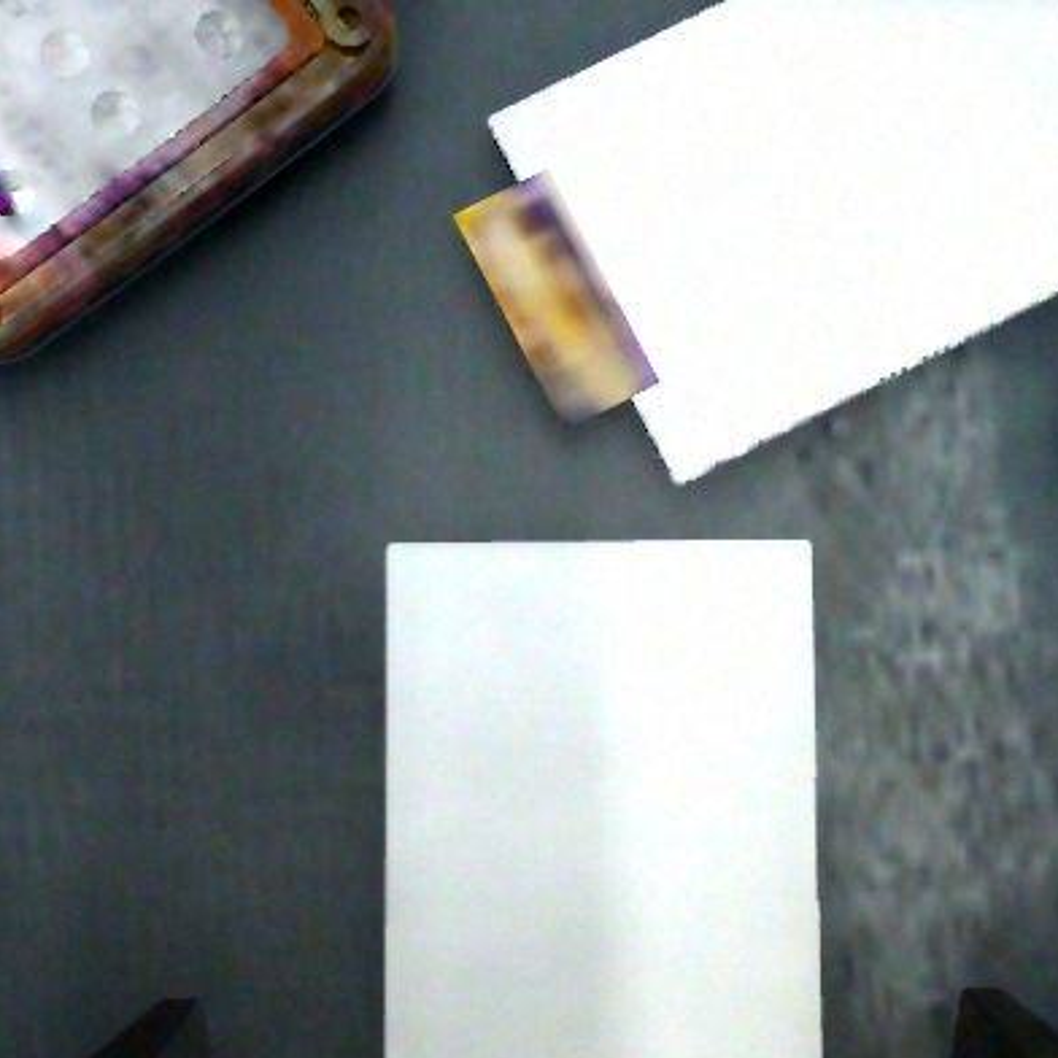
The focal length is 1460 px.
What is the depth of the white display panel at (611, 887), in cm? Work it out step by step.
Physical size ~ 4.1 cm
Endpoints: (386, 887), (817, 887)
Apparent size = 817 - 386 = 431 px
Depth = focal length * physical size / apparent size = 1460 * 4.1 / 431 = 13.9 cm
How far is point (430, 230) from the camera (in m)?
0.147
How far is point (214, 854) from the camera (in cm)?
14.2
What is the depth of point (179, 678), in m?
0.143
